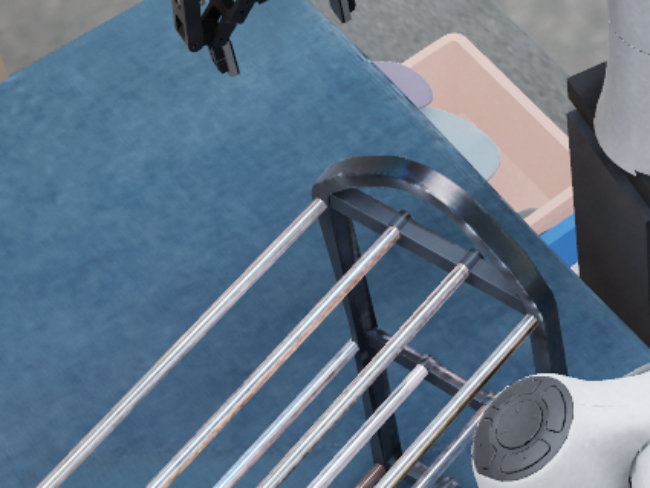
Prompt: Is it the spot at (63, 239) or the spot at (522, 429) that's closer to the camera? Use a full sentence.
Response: Between the spot at (63, 239) and the spot at (522, 429), the lens is nearest to the spot at (522, 429).

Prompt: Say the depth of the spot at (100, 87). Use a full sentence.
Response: The depth of the spot at (100, 87) is 2.15 meters.

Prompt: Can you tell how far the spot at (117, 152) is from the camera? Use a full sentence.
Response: The spot at (117, 152) has a depth from the camera of 2.10 meters.

